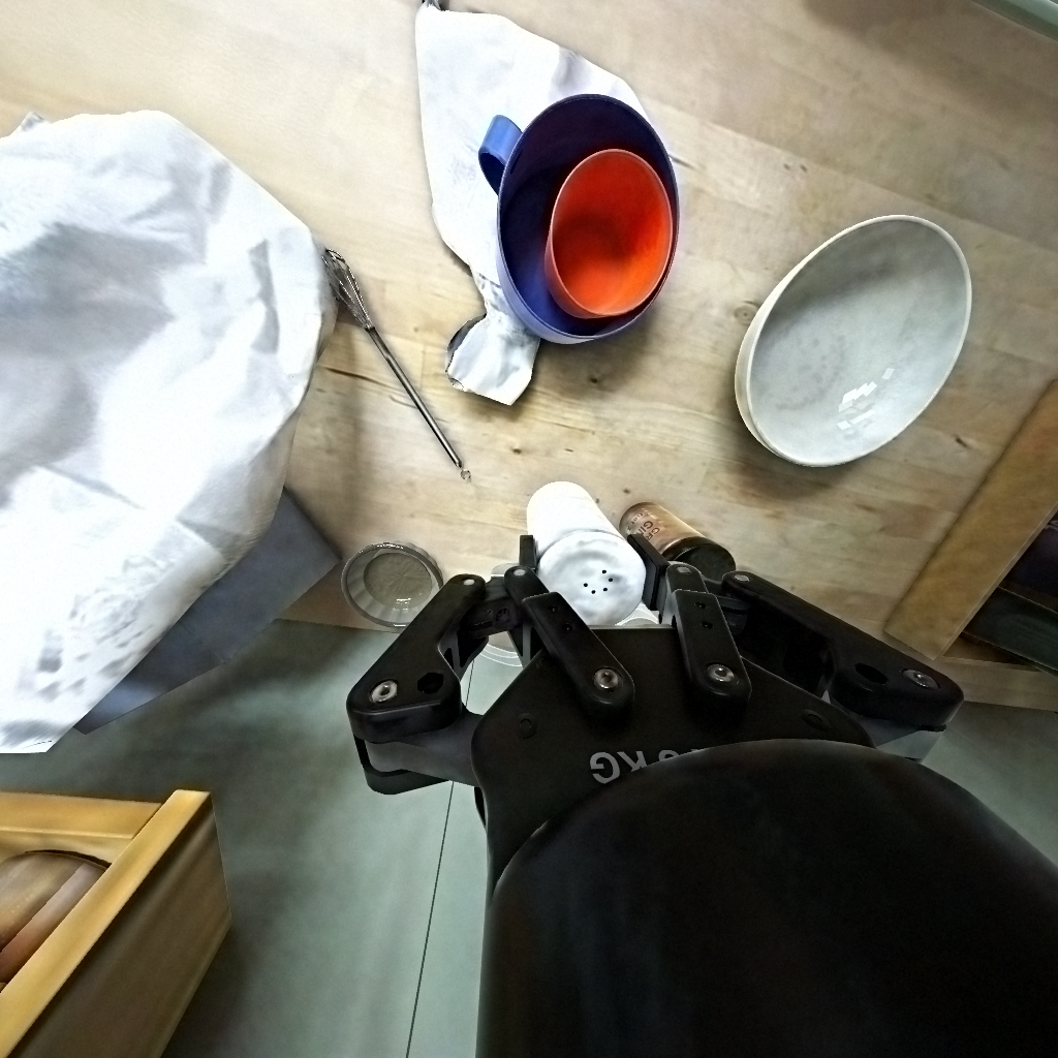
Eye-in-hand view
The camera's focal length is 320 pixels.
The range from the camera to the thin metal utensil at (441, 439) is 0.258 metres.
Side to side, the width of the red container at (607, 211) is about 0.073 metres.
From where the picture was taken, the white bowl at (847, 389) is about 0.255 metres away.
